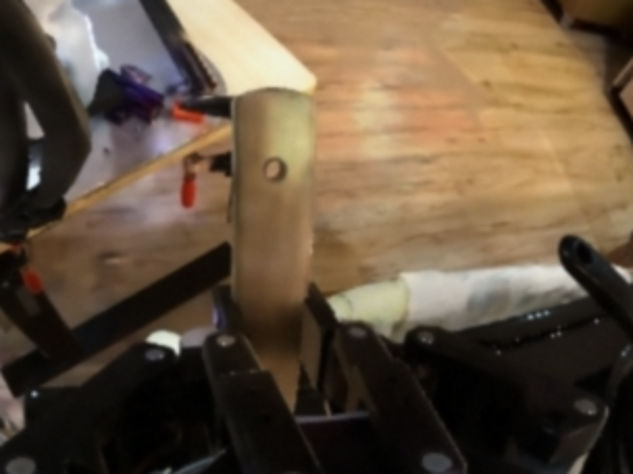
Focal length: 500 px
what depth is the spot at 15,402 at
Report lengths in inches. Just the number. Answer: 40.7
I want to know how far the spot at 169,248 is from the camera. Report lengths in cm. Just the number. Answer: 133.9
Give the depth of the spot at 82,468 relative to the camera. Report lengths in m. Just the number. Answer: 0.073
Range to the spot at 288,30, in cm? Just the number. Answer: 188.4
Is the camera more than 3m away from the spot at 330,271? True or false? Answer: False.
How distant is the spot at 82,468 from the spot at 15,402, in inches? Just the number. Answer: 48.9
